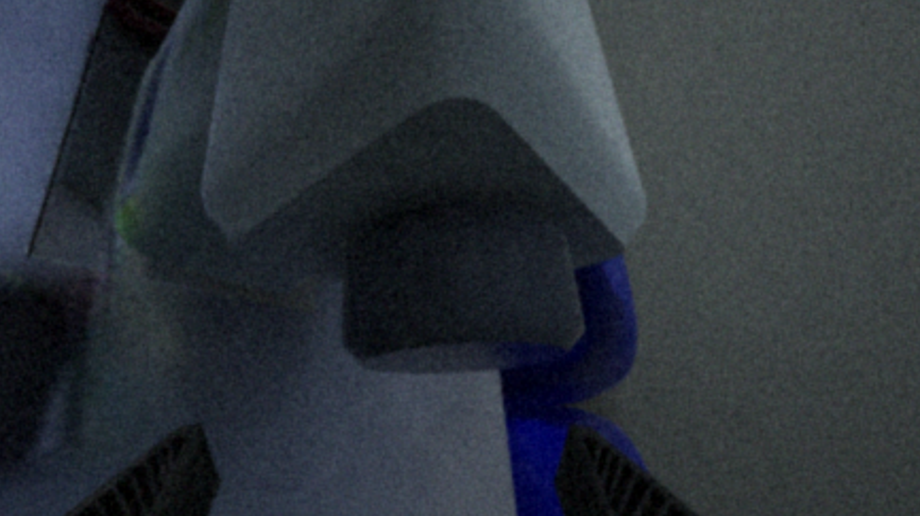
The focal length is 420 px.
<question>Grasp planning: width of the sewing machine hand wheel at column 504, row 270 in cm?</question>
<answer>Something like 6.7 cm.</answer>
